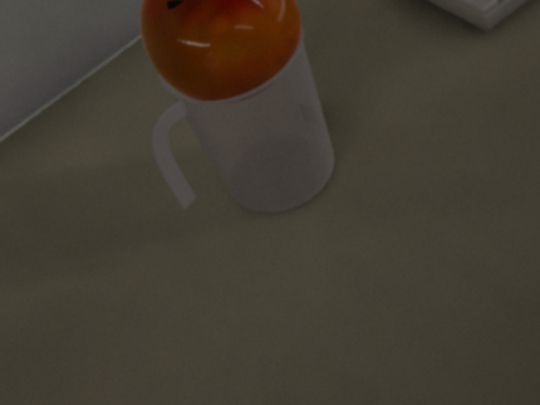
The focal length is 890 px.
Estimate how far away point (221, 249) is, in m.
0.49
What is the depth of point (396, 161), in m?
0.49
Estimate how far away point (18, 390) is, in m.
0.47
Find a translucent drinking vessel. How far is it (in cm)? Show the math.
Position in the image: (273, 125)
Endpoints: (153, 153), (322, 110)
Span in the image = √((322 - 153)² + (153 - 110)²) = 174 px
True span ≈ 9.4 cm
Distance = focal length · true span / span in the image = 890 · 9.4 / 174 = 48.1 cm
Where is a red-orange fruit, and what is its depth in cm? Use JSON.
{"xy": [226, 16], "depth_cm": 40.8}
